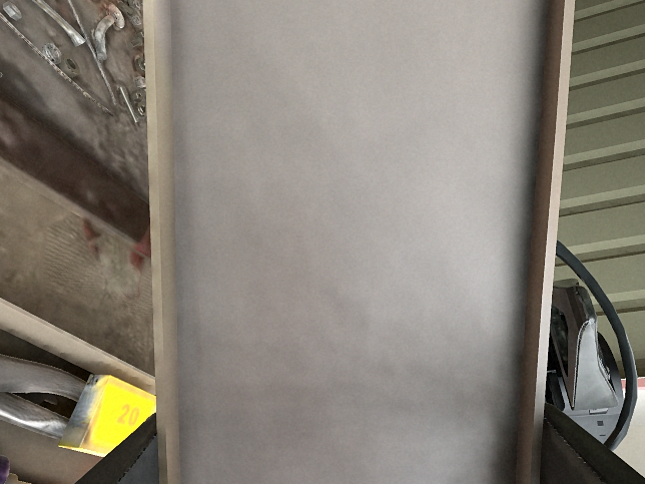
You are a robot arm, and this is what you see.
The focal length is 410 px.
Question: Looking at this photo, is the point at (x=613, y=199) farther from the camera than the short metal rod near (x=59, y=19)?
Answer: Yep

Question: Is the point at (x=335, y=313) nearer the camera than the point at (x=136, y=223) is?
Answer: Yep

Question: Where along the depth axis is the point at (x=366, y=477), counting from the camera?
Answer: 9.6 centimetres

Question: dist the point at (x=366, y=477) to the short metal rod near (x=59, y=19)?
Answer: 32.8 centimetres

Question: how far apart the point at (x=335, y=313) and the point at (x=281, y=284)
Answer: 1.4 centimetres

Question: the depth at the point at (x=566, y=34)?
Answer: 8.3 centimetres

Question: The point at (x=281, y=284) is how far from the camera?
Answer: 9.4 centimetres

